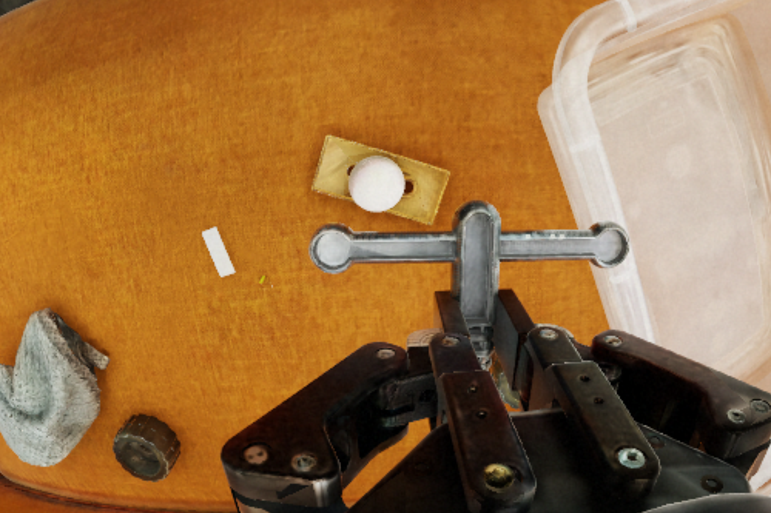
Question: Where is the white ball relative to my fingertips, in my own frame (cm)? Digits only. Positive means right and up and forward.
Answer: (-3.8, +2.4, +12.7)

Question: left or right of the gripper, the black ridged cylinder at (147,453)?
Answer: left

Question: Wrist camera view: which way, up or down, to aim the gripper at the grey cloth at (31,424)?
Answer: down

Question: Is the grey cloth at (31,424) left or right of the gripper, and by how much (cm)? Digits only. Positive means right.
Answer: -32.8

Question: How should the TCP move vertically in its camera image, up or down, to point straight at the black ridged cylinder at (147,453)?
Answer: down

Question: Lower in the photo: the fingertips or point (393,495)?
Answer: point (393,495)

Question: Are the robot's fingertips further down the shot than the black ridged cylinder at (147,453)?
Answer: no

